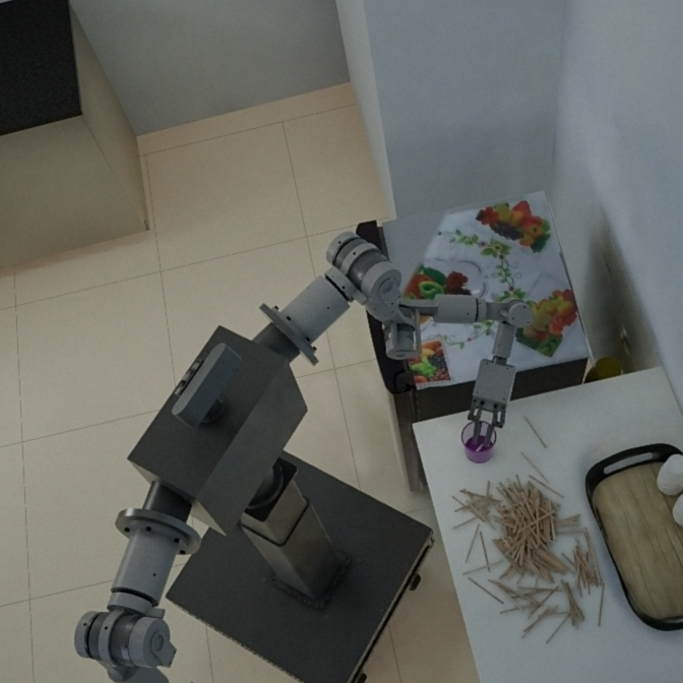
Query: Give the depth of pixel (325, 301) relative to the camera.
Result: 6.8 feet
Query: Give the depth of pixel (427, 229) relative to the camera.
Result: 9.8 feet
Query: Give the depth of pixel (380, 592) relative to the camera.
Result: 9.8 feet
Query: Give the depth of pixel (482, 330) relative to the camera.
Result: 9.2 feet
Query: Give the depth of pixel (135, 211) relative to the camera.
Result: 13.1 feet
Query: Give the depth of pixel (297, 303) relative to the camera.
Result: 6.9 feet
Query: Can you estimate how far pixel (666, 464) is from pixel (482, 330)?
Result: 2.0 feet
